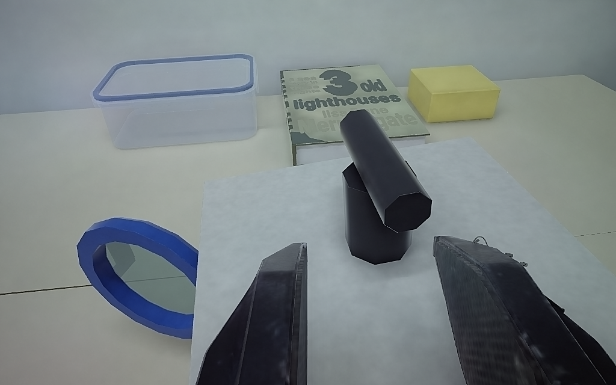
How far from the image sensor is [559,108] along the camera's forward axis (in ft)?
1.994

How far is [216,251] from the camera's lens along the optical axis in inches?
6.01

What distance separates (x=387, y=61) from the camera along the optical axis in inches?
27.76

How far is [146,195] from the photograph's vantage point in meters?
0.458

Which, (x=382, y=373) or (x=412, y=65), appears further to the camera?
(x=412, y=65)

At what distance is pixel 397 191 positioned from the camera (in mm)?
106

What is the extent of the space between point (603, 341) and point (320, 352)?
76mm

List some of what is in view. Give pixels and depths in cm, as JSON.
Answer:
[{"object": "yellow box", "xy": [471, 95], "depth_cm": 55.8}, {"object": "clear plastic box", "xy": [239, 111], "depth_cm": 52.7}]

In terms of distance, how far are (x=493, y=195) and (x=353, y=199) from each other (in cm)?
7.0

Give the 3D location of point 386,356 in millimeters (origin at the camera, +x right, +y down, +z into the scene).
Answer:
(22, 45, 113)

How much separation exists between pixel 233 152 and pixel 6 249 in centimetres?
25.9

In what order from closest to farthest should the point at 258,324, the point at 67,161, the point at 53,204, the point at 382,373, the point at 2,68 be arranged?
the point at 258,324
the point at 382,373
the point at 53,204
the point at 67,161
the point at 2,68

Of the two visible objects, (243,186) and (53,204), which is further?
(53,204)

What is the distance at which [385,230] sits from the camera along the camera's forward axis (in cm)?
13.2

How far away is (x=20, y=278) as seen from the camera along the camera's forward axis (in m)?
0.362

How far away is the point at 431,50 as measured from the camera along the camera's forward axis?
701 millimetres

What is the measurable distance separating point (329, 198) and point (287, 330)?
0.112 meters

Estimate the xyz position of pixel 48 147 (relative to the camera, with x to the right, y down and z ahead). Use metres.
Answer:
(-0.351, -0.061, 0.552)
